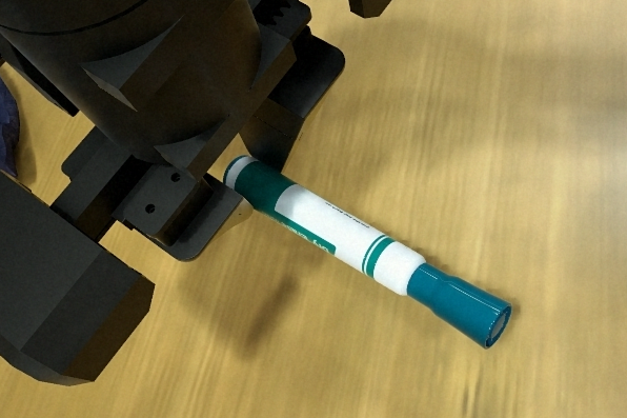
Question: Judging by the image, how wide do you think the marker at [345, 239] is (mm)? Reply in plain English.
Answer: It's about 17 mm across.

Question: Checking: how far is the marker at [345, 239] from my camera right now (mm)? Reply in plain English.
Answer: Estimated at 240 mm.

